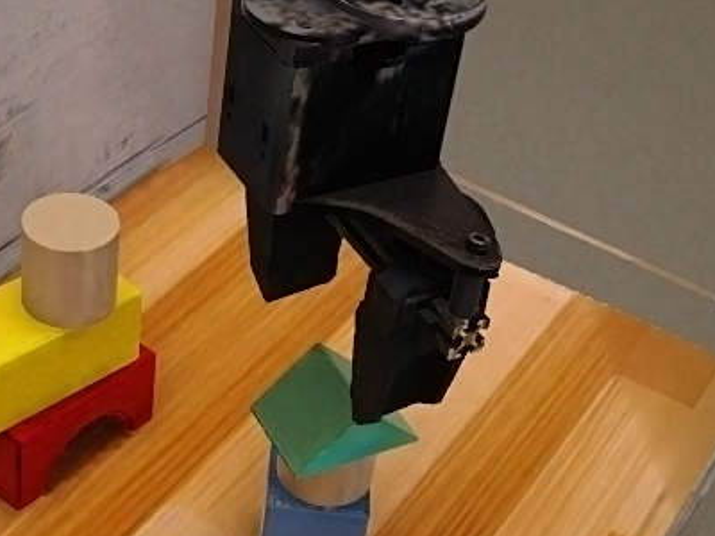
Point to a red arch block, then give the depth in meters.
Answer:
(0, 472), 0.487 meters

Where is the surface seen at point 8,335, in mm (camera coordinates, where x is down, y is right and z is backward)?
(20, -102, -468)

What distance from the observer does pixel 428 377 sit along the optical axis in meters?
0.41

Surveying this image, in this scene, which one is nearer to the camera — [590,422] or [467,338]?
[467,338]

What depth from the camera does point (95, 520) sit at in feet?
1.62

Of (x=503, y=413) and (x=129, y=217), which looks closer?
(x=503, y=413)

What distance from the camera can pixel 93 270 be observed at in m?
0.46

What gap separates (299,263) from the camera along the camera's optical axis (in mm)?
439

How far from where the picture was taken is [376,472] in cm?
52.7

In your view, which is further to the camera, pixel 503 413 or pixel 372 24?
pixel 503 413

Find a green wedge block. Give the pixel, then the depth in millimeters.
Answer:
(308, 413), 442 millimeters

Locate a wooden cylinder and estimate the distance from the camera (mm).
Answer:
(77, 286), 464 mm

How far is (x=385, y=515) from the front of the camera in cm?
51.2

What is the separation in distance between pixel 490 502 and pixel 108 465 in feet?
0.41

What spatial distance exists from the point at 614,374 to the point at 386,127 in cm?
24.0

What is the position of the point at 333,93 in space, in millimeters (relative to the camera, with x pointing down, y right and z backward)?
(-38, -5, -354)

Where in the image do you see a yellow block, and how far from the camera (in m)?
[13,360], 0.462 m

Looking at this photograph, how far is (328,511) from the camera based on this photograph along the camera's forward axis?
0.47 metres

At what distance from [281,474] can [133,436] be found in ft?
0.24

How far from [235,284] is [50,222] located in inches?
5.41

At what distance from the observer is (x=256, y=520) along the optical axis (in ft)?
1.65
